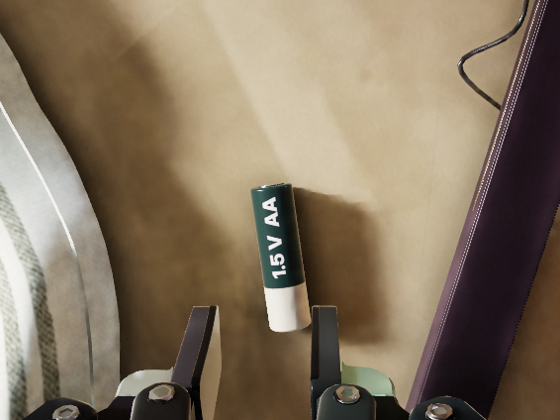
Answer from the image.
Input: aligned with the surface at column 467, row 289 within 3cm? Answer yes or no.
Output: no
Input: From the wrist cam's point of view, where is the surface at column 18, row 132 relative to the gripper's aim, horizontally and vertically?
Output: Move 7.5cm left and 5.0cm up.
Input: Lateral shift needed to align the end effector with the battery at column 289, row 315?
Output: Roughly 0.6cm right for the battery.
Input: What lateral correction lines the TCP up with the surface at column 18, row 222?
Output: It comes to 7.4cm left.
